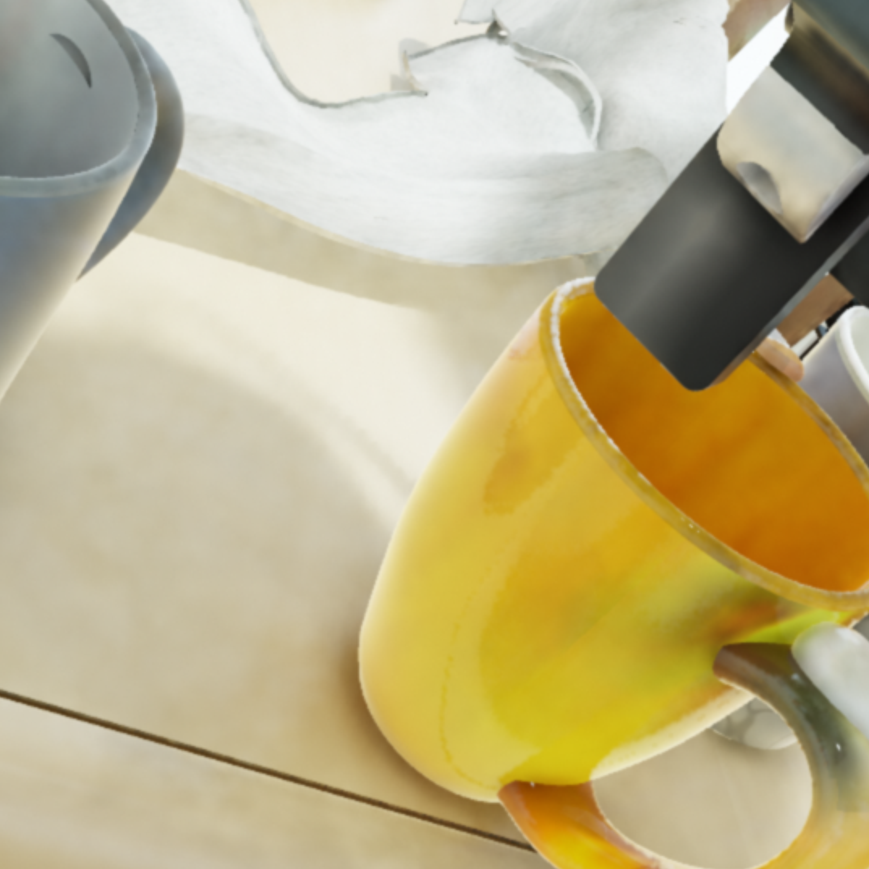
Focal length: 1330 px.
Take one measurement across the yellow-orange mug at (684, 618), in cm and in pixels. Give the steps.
Real size ≈ 11.1 cm
Opposite edges: (532, 846), (823, 410)
Size in the image = √((823 - 532)² + (846 - 410)²) = 524 px
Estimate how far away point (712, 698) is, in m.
0.248
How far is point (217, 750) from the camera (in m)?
0.265
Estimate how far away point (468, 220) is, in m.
0.407
